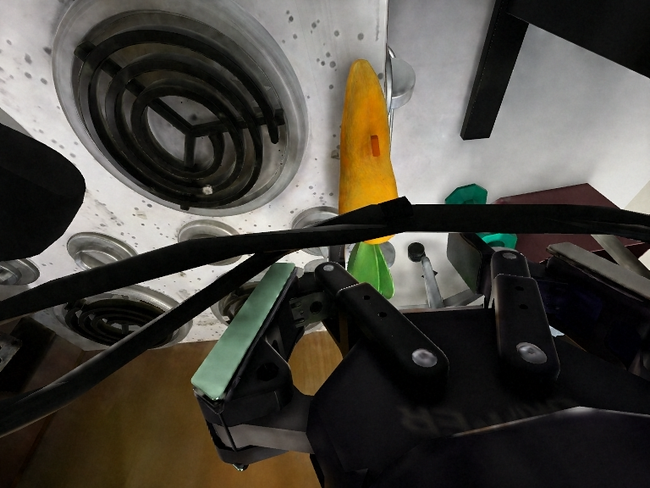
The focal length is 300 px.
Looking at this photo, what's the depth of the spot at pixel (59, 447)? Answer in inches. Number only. 12.7
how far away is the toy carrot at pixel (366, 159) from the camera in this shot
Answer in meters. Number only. 0.166
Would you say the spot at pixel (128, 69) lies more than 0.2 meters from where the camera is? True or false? false
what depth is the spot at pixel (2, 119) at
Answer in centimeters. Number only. 16.8
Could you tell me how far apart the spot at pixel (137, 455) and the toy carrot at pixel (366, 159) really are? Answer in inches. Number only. 14.7
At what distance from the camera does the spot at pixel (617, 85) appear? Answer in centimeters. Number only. 72.6
